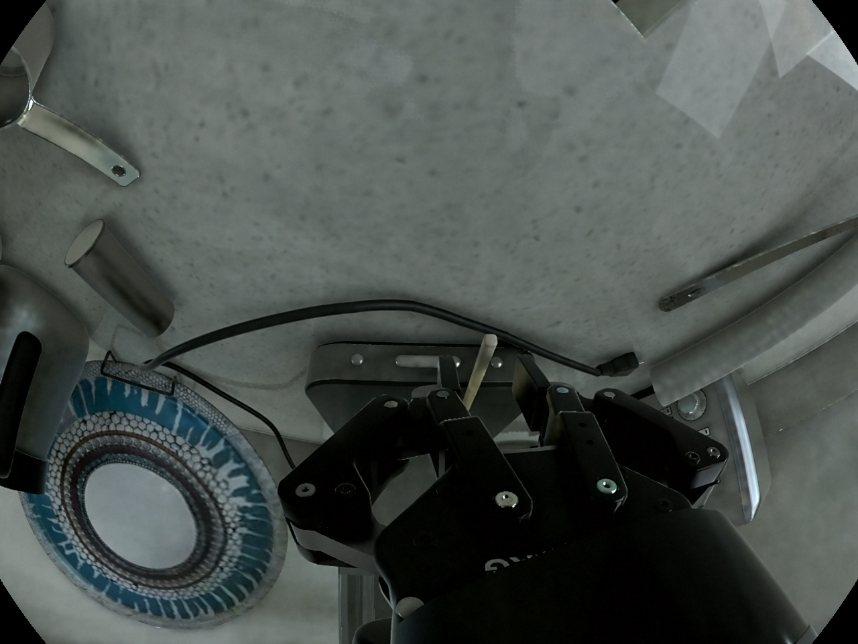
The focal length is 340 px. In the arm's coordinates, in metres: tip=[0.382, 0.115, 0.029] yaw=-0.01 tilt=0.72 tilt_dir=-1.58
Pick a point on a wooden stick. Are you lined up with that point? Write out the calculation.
Wooden stick: pixel (480, 362)
Going straight down, the gripper lands at: (481, 358)
Error right in the image ≈ 0.001 m
Error up in the image ≈ -0.004 m
Image right, in the arm's axes = (cos(yaw), sin(yaw)) = (cos(-0.01), sin(-0.01)) = (1.000, -0.010)
Image up, in the arm's axes = (-sin(yaw), cos(yaw)) = (0.010, 1.000)
Move = error right × image right + error up × image up = 0.001 × (1.000, -0.010) + (-0.004) × (0.010, 1.000) = (0.001, -0.004) m
Goal = tip + move = (0.382, 0.115) + (0.001, -0.004) = (0.383, 0.111) m
Distance to move = √(0.001² + (-0.004)²) = 0.004 m
Lined up (within 0.02 m)? 0.004 < 0.02, so yes
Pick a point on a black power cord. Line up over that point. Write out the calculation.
Black power cord: pixel (631, 364)
Going straight down, the gripper lands at: (481, 358)
Error right in the image ≈ 0.153 m
Error up in the image ≈ -0.086 m
Image right, in the arm's axes = (cos(yaw), sin(yaw)) = (cos(-0.01), sin(-0.01)) = (1.000, -0.010)
Image up, in the arm's axes = (-sin(yaw), cos(yaw)) = (0.010, 1.000)
Move = error right × image right + error up × image up = 0.153 × (1.000, -0.010) + (-0.086) × (0.010, 1.000) = (0.152, -0.088) m
Goal = tip + move = (0.382, 0.115) + (0.152, -0.088) = (0.534, 0.027) m
Distance to move = √(0.152² + (-0.088)²) = 0.176 m
Already lined up (within 0.02 m)? 0.176 ≥ 0.02, so no
